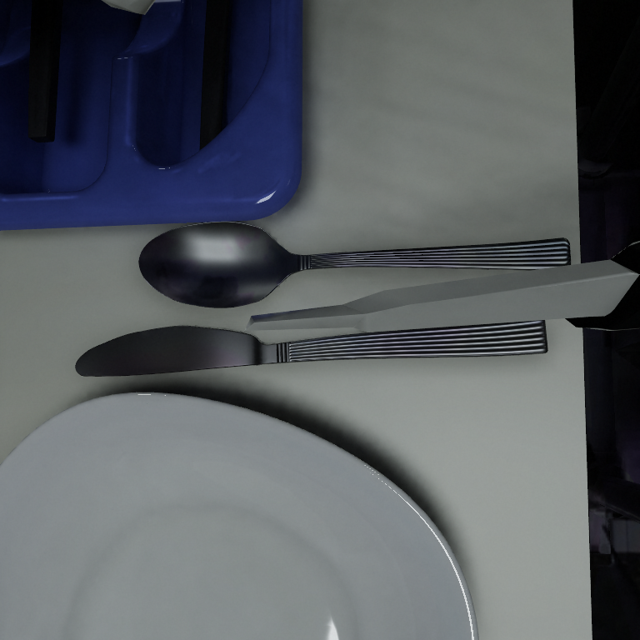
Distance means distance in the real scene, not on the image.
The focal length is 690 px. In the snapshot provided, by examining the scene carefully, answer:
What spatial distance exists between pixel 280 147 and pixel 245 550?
0.166m

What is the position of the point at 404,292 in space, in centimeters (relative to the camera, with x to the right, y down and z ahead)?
(1.7, -0.6, 14.3)

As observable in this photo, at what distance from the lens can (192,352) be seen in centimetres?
30.9

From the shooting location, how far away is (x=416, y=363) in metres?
0.296

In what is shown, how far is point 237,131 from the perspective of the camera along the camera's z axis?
0.900ft

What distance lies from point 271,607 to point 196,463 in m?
0.067

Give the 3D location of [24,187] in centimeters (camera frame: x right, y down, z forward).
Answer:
(-13.5, -6.0, 31.7)

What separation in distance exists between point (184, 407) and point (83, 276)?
0.099 metres

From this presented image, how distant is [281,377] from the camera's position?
305 mm

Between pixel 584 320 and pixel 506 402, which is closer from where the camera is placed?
pixel 584 320

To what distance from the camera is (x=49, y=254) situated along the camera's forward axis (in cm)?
33.0

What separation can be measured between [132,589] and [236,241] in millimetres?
158

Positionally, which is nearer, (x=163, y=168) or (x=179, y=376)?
(x=163, y=168)

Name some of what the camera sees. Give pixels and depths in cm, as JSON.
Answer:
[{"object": "spoon", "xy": [218, 264], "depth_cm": 31.4}, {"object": "knife", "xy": [198, 340], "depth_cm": 30.9}]

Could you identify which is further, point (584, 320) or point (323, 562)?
point (323, 562)

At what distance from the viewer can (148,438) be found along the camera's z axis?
0.277m

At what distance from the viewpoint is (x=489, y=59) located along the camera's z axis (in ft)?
1.017

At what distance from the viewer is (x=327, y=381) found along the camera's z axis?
301mm
